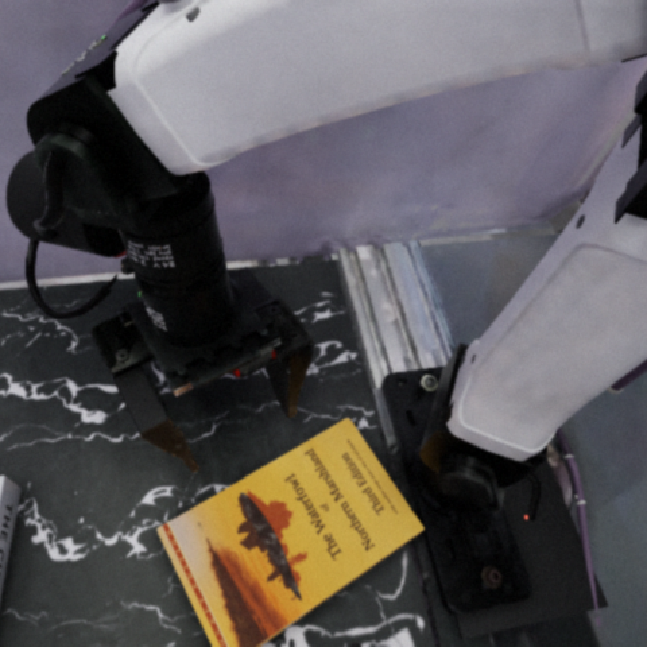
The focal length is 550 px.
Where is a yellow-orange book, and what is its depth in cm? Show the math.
Pixel: (239, 535)
Endpoints: (190, 598), (392, 480)
Apparent size = √((392 − 190)² + (598 − 480)²) = 234 px
Physical size ≈ 17.5 cm
Distance = focal length × physical size ÷ apparent size = 550 × 17.5 ÷ 234 = 41.1 cm
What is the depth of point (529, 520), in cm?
45.8
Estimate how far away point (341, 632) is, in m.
0.40
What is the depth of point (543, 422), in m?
0.29
